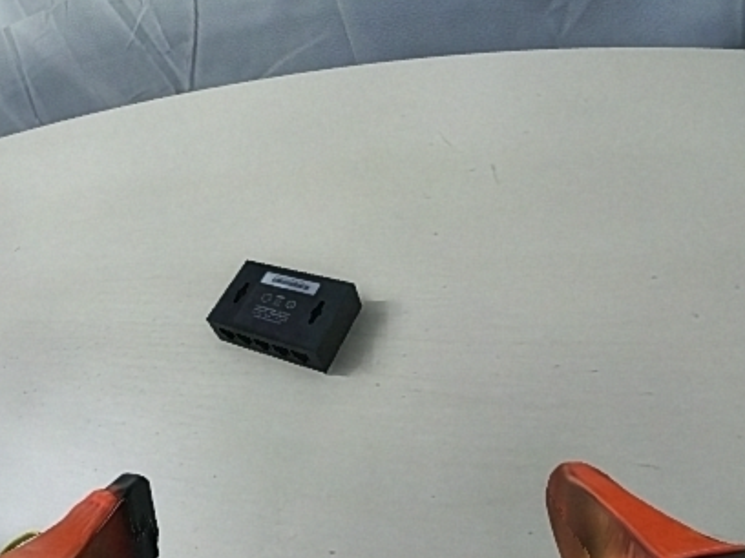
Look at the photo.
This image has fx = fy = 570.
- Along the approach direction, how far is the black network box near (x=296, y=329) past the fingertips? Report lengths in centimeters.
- ~20.1 centimeters
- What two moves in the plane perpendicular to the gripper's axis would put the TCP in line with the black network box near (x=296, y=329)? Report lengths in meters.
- left by 0.027 meters, then down by 0.029 meters
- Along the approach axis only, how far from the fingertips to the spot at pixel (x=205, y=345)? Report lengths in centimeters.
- ~23.6 centimeters
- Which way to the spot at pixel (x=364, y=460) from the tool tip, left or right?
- right
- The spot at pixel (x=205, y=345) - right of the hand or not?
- no
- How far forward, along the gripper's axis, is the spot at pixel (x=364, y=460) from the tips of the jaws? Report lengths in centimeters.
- ~14.5 centimeters
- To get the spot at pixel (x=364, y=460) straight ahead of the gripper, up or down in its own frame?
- down
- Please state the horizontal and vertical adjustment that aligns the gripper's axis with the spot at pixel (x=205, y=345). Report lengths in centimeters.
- left by 9.0 centimeters, then down by 5.5 centimeters
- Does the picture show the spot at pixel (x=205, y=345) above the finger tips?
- yes
